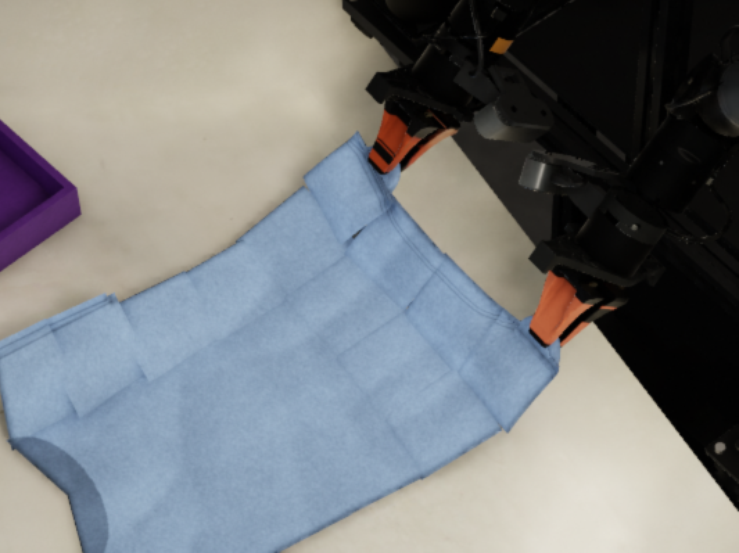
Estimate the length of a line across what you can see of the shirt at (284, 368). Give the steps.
Real size ≈ 38.8 cm
Edges: (67, 496), (458, 266)
Apparent size = √((458 − 67)² + (496 − 266)²) = 454 px
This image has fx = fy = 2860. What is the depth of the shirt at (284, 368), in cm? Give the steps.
Distance = focal length × real size ÷ apparent size = 2860 × 38.8 ÷ 454 = 244.4 cm
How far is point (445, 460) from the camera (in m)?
2.401
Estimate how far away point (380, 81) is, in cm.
241.6
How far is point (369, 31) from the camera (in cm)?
268.8
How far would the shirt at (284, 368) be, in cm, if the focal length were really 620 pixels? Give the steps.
Distance = focal length × real size ÷ apparent size = 620 × 38.8 ÷ 454 = 53.0 cm
